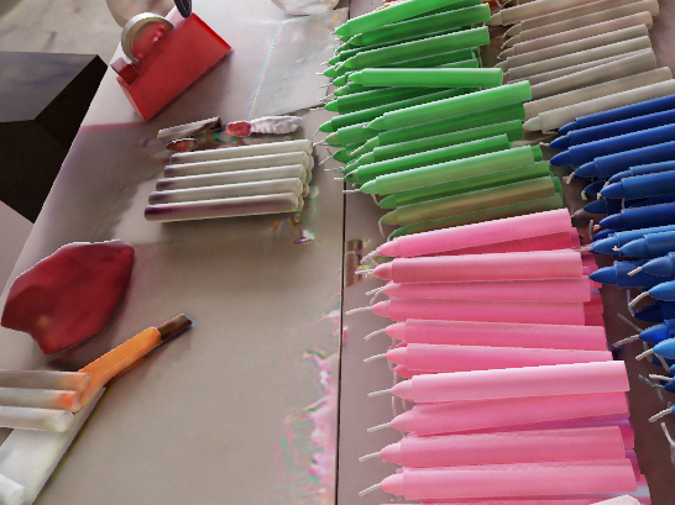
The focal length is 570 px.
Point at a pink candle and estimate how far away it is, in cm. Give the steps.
Pixel: (566, 341)
Edges: (379, 330), (605, 338)
Size in pixels = √((605 - 379)² + (338 - 330)²) = 226 px
Physical size ≈ 20.4 cm
Distance = focal length · physical size / size in pixels = 570 · 20.4 / 226 = 51.5 cm
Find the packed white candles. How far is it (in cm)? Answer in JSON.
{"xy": [198, 172], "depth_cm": 81.9}
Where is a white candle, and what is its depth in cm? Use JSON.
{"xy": [543, 119], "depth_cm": 70.4}
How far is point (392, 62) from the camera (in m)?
0.782
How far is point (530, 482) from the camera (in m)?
0.449
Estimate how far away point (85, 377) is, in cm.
69.1
